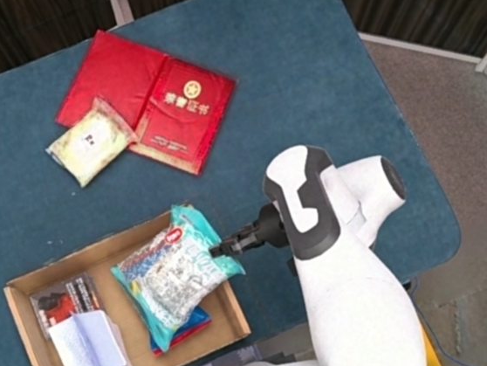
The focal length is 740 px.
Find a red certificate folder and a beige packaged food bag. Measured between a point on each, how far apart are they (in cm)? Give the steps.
Red certificate folder: pixel (168, 114), depth ≈ 149.2 cm
Beige packaged food bag: pixel (99, 141), depth ≈ 145.7 cm
Gap in the image plane ≈ 14.7 cm
Depth gap = 149.2 - 145.7 = 3.5 cm
Total distance = √(gap in the image plane² + depth gap²) = √(14.7² + 3.5²) = 15.1 cm
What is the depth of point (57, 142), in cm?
146.7
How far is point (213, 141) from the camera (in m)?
1.478
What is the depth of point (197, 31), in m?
1.545
